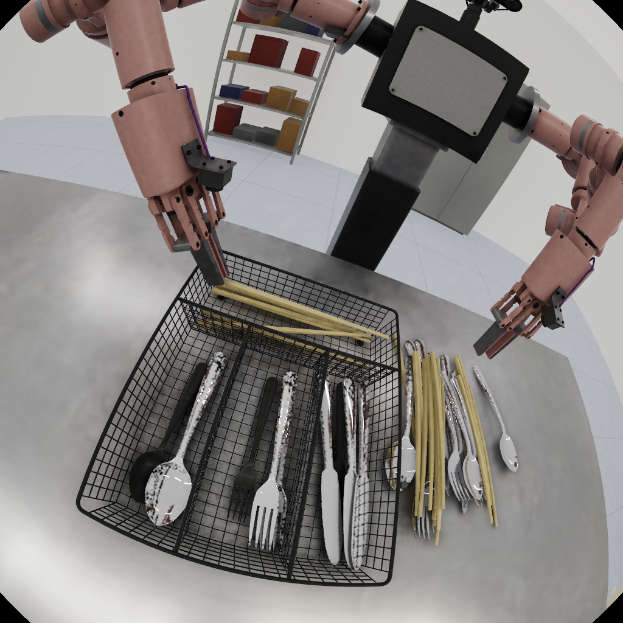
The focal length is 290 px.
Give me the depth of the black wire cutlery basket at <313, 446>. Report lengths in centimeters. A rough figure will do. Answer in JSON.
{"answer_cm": 23}

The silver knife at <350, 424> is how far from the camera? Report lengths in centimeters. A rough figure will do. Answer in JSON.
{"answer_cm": 29}

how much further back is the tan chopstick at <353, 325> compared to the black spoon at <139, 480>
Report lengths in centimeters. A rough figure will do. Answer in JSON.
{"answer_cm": 13}

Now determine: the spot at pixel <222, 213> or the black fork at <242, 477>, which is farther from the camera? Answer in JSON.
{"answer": "spot at pixel <222, 213>"}

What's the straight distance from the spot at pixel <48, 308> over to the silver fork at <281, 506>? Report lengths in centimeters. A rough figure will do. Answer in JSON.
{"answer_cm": 36}

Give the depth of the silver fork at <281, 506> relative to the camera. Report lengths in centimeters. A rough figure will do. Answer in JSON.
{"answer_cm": 22}

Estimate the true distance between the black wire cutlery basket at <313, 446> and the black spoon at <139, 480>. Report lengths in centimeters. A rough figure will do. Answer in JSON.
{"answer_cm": 16}

